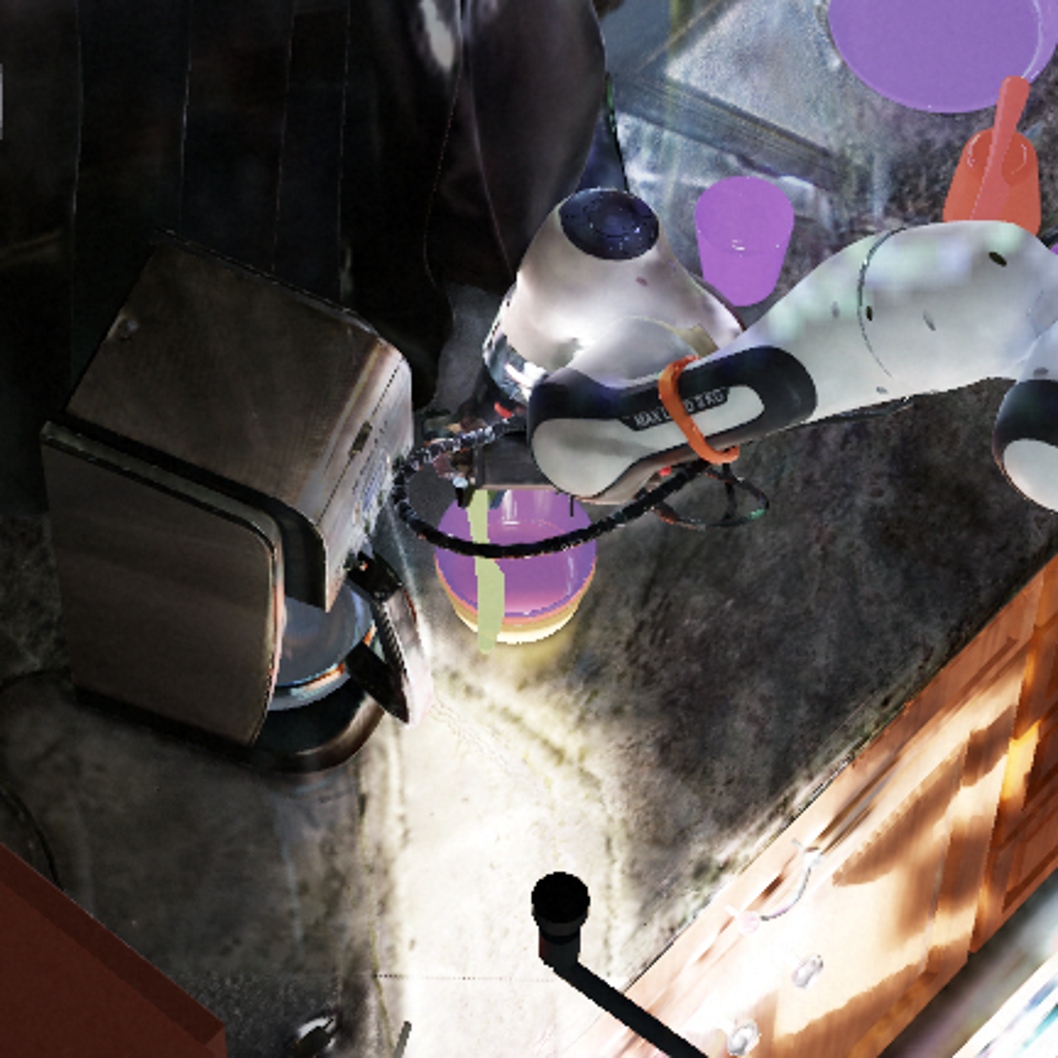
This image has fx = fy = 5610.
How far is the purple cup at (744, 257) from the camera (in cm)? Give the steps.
Actual span: about 10.1 cm
Edges: (744, 176), (744, 306)
Apparent span = 306 - 176 = 130 px
Depth = focal length * actual span / apparent span = 5610 * 10.1 / 130 = 435.9 cm
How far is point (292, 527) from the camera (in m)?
3.862
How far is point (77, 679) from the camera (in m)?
4.118
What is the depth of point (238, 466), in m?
3.844
